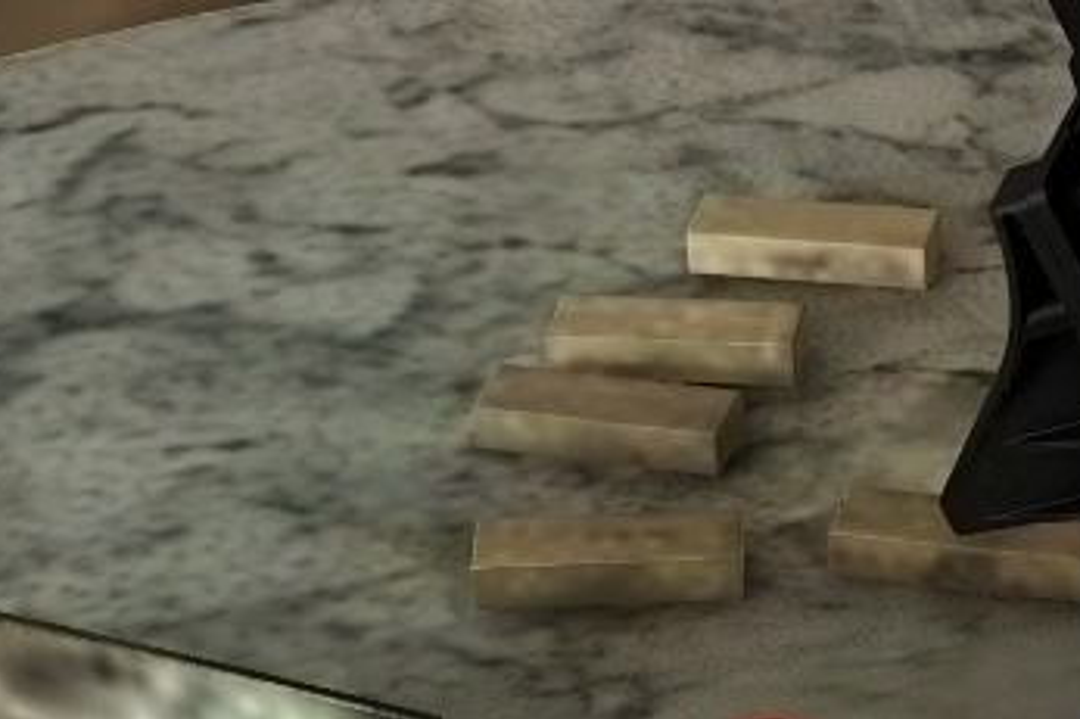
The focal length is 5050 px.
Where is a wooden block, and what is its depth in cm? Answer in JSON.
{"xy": [527, 393], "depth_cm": 148.7}
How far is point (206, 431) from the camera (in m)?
1.510
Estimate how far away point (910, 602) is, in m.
1.413
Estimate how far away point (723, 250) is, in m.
1.557
